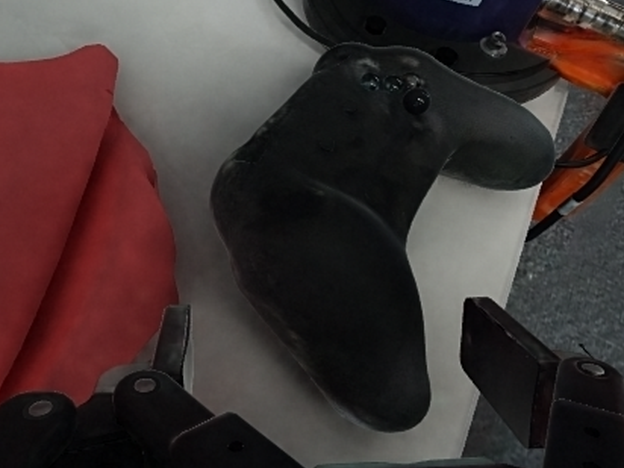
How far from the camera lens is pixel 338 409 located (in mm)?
199

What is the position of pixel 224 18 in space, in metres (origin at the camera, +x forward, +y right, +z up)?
(0.304, -0.050, 0.120)

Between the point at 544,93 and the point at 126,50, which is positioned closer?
the point at 126,50

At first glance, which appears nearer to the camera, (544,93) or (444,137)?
(444,137)

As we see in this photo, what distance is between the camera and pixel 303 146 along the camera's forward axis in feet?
0.685

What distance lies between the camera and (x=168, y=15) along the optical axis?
298 millimetres

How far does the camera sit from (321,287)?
18.2 centimetres

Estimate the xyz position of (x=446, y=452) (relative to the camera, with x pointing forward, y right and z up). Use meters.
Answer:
(0.214, 0.045, -0.075)

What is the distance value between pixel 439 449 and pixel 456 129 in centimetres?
12.0

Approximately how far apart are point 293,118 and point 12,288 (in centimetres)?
11.7

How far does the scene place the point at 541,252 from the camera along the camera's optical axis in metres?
1.189

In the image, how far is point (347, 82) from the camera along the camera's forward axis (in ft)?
0.766

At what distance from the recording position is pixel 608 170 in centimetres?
29.8

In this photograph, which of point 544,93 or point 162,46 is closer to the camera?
point 162,46

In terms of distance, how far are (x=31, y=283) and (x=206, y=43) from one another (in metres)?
0.162

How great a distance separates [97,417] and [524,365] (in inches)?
3.66

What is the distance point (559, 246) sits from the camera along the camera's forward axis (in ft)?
3.954
